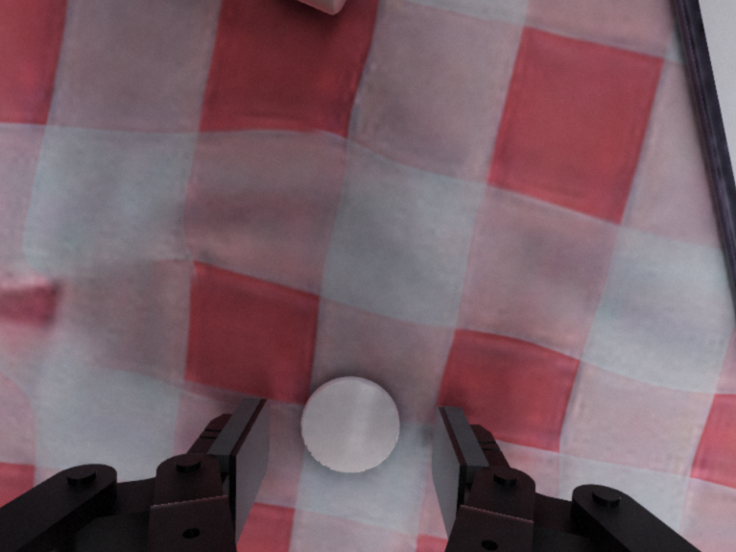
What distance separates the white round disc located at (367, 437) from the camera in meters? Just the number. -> 0.157
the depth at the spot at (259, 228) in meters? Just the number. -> 0.156
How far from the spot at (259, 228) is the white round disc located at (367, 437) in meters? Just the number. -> 0.069
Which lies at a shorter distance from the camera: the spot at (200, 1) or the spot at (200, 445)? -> spot at (200, 445)
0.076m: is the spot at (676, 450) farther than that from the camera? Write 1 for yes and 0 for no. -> 1
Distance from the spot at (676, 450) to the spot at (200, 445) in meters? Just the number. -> 0.143
